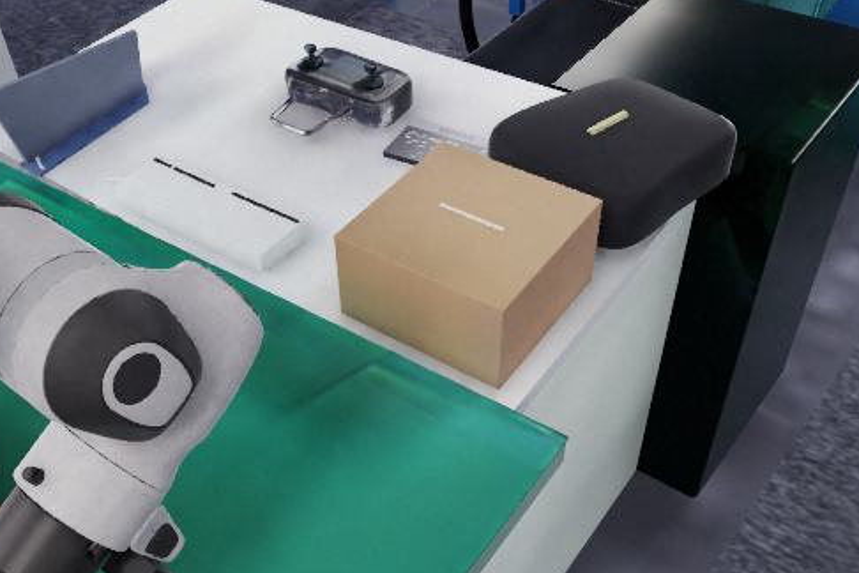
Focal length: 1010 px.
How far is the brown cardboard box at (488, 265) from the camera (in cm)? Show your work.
Real span: about 25.1 cm
Endpoints: (367, 206), (570, 305)
Span in the image = sqrt((570 - 367)^2 + (305 - 206)^2) = 226 px
Distance = focal length * real span / span in the image = 1010 * 25.1 / 226 = 112.2 cm
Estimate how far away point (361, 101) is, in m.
1.41
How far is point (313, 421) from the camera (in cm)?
103.2
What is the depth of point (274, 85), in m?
1.54
